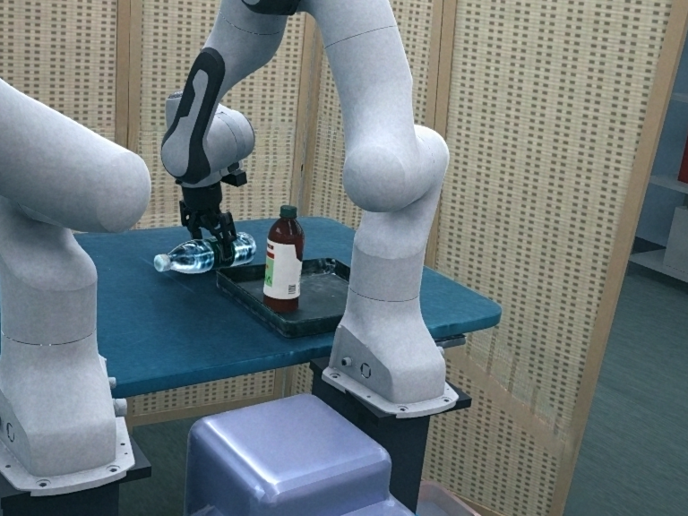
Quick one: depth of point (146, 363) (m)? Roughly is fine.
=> 1.4 m.
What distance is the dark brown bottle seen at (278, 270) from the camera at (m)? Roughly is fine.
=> 1.6 m.
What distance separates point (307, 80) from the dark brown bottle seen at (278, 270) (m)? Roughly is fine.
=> 1.0 m.
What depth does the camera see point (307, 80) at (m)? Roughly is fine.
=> 2.4 m.
